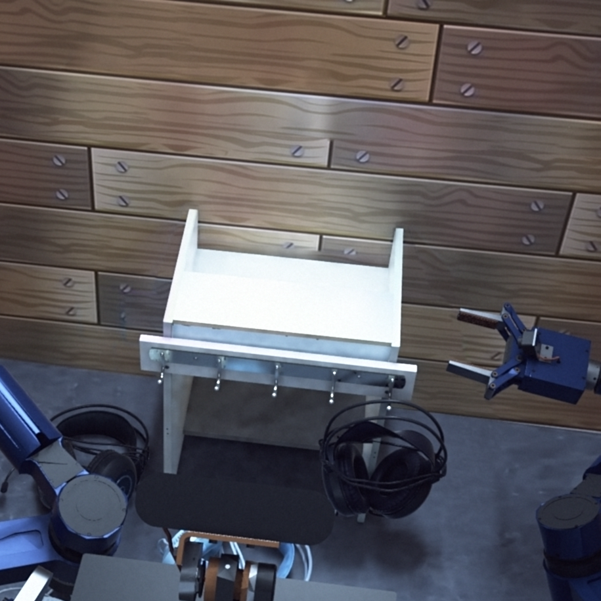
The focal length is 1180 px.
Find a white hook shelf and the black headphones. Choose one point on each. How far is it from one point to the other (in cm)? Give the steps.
White hook shelf: at (280, 351), depth ≈ 164.1 cm
Black headphones: at (128, 472), depth ≈ 186.0 cm
Offset across the image ≈ 30.6 cm
Depth offset = 186.0 - 164.1 = 21.9 cm
Distance = sqrt(offset across the image^2 + depth offset^2) = sqrt(30.6^2 + 21.9^2) = 37.6 cm
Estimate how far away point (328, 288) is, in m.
1.69
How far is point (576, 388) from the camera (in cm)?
155.2
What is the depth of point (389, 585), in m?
1.82
